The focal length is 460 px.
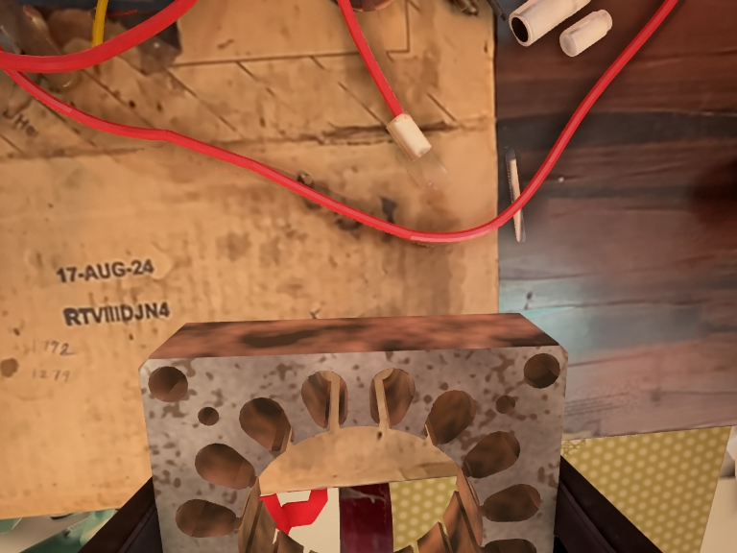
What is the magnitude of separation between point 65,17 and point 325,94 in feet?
0.342

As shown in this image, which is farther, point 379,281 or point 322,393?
point 379,281

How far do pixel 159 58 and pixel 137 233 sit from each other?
72 mm

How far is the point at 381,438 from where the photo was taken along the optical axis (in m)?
0.221

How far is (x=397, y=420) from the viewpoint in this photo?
3.15 inches

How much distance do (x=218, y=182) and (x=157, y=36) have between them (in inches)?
2.37

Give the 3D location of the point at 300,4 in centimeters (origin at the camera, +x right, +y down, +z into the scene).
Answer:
(-2.7, -10.8, 18.2)

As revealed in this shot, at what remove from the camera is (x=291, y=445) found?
21.9cm

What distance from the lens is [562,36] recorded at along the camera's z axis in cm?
18.6

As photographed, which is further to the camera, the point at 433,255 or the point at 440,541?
the point at 433,255

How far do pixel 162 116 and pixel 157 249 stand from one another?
55mm

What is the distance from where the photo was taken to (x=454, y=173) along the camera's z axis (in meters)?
0.198

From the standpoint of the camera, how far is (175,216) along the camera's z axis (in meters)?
0.195

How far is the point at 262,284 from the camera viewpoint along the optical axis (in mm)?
203

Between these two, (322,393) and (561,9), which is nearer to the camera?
(322,393)

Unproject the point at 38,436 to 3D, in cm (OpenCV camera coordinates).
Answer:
(-15.3, 7.4, 21.1)

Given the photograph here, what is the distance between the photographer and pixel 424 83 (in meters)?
0.190

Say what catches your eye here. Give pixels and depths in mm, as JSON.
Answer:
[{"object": "white fitting", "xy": [587, 34], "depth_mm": 182}, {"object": "small stick", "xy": [510, 161], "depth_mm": 197}, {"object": "red cable", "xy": [640, 39], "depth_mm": 189}]
